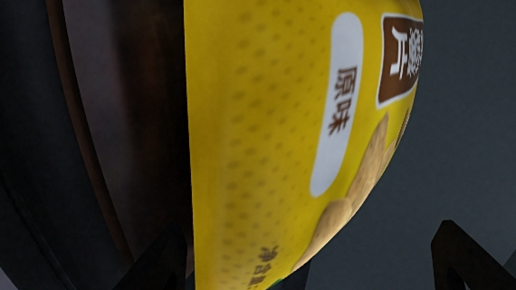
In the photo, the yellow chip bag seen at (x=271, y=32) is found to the left of the gripper.
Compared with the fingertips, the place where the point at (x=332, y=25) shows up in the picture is higher.
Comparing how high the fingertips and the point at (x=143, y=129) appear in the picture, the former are lower.
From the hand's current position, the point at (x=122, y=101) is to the left.
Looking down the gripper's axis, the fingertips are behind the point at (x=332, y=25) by 0.030m.
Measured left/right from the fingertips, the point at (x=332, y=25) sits 0.004m right.
